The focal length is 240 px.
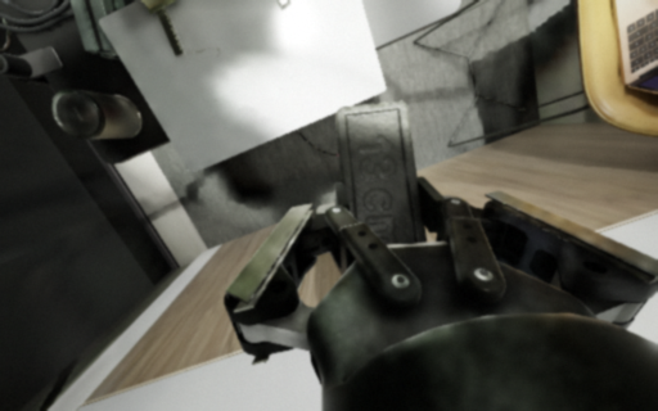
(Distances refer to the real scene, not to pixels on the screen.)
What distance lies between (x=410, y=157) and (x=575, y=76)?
56.84 inches

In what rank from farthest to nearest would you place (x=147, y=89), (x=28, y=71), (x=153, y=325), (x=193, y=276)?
(x=193, y=276), (x=153, y=325), (x=28, y=71), (x=147, y=89)

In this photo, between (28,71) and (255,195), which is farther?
(255,195)

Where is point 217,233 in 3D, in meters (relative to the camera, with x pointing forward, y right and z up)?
(1.417, -0.653, -0.162)

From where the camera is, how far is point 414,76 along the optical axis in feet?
3.956

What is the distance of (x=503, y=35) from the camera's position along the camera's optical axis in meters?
1.165

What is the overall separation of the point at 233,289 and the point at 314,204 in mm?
1310

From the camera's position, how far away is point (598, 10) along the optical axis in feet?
1.652

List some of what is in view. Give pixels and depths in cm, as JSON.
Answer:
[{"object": "metal cup", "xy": [76, 118], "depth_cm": 30.6}, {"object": "yellow chair", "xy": [640, 111], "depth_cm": 53.5}, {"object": "cable coil", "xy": [54, 16], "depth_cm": 32.1}]

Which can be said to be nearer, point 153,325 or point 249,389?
point 249,389

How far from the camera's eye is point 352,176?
0.161 m

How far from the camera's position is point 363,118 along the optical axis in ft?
0.548

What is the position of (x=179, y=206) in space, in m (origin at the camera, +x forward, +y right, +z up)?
(1.360, -0.843, -0.004)

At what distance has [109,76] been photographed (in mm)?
353

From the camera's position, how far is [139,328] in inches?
33.33

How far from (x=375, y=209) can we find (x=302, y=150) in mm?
1189

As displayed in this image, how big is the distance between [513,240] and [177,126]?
38.3 cm

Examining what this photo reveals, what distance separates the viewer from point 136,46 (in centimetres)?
29.6
